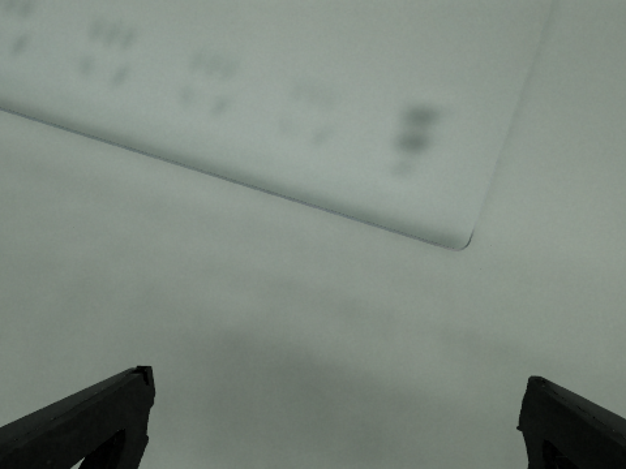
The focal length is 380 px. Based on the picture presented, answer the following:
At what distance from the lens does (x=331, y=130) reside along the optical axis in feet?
0.509

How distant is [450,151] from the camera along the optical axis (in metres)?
0.153

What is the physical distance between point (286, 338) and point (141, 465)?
88 millimetres

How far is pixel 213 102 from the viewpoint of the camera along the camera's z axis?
0.157 meters

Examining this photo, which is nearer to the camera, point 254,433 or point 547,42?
point 547,42

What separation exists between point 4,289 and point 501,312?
214 millimetres

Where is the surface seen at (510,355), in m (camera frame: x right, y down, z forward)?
(0.085, 0.052, 0.160)

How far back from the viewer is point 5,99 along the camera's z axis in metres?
0.162

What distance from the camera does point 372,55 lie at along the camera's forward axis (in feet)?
0.498

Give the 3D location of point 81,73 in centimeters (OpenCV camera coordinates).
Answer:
(-9.4, -6.6, 16.0)

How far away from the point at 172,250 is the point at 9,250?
2.78 inches

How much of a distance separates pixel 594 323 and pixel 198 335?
16.9 centimetres

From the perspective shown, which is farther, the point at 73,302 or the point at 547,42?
the point at 73,302

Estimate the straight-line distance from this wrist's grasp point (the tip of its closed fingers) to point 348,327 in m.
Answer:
0.071

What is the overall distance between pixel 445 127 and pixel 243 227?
0.093 metres

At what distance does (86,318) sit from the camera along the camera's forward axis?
170mm

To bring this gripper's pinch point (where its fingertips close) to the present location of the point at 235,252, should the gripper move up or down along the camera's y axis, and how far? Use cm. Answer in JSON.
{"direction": "up", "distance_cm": 3.1}

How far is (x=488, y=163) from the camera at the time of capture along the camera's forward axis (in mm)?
152

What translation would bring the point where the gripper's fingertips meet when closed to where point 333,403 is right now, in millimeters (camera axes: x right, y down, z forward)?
(4, 35, 74)

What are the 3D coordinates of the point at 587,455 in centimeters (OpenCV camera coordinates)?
(4.8, 3.8, 6.4)

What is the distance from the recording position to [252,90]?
0.156 metres

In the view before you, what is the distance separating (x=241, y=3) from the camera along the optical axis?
153mm

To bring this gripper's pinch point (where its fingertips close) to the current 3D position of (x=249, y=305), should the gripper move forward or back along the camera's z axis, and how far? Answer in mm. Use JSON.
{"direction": "forward", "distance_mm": 72}

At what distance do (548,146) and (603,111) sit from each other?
2.5cm
